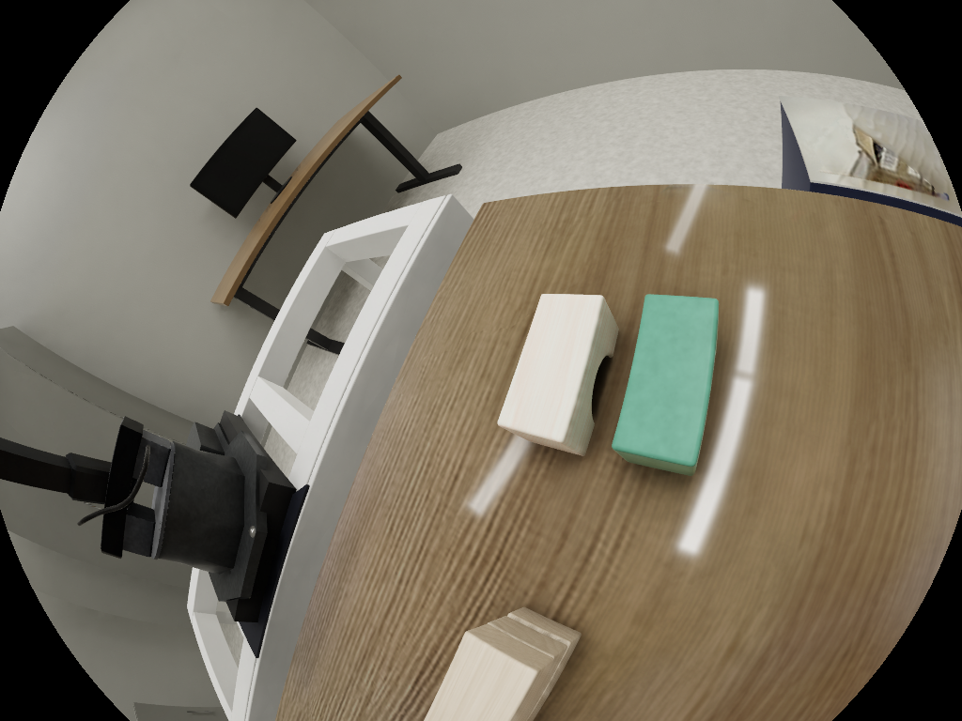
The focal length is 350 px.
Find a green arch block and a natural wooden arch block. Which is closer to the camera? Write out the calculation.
Green arch block: at (675, 406), depth ~ 9.6 cm
Natural wooden arch block: at (530, 408), depth ~ 12.6 cm
Depths: 9.6 < 12.6
Closer: green arch block
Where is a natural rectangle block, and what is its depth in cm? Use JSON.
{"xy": [481, 660], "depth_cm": 7.9}
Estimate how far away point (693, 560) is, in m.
0.093
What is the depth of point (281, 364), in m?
0.396
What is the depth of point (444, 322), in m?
0.218
